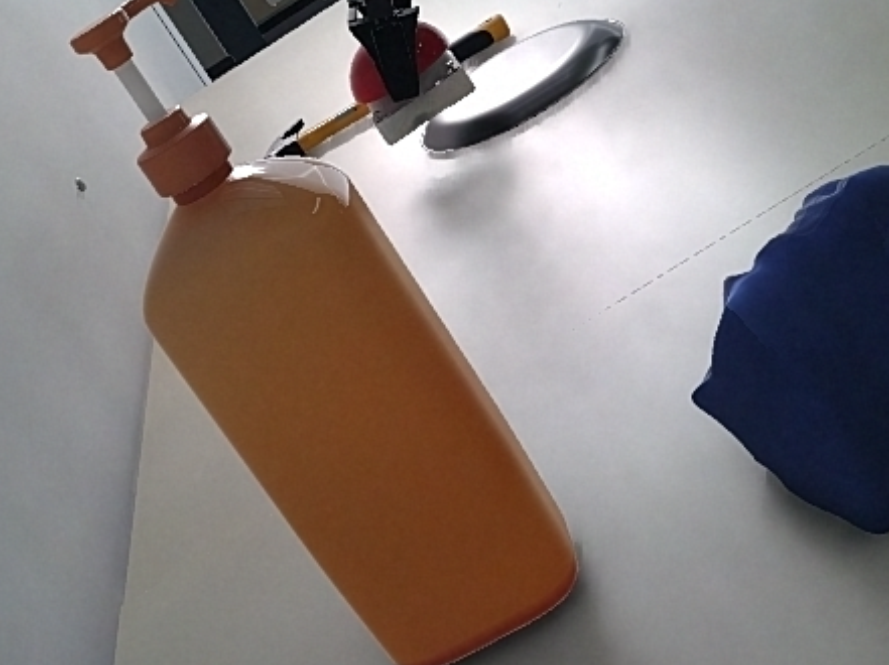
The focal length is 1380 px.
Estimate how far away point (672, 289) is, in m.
0.736
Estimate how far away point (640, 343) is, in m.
0.706
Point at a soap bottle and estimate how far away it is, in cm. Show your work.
Pixel: (394, 476)
Edges: (94, 22), (503, 636)
Span in pixels = sqrt((503 - 94)**2 + (636 - 22)**2) = 738 px
Actual span ~ 29.2 cm
Distance = focal length * actual span / span in pixels = 1380 * 29.2 / 738 = 54.6 cm
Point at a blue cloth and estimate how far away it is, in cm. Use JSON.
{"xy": [833, 309], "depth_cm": 50.1}
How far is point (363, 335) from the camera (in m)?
0.519
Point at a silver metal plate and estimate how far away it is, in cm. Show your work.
Pixel: (496, 111)
Edges: (421, 139), (623, 24)
Span in pixels = sqrt((623 - 421)**2 + (139 - 24)**2) = 232 px
Actual span ~ 19.7 cm
Distance = focal length * actual span / span in pixels = 1380 * 19.7 / 232 = 117.2 cm
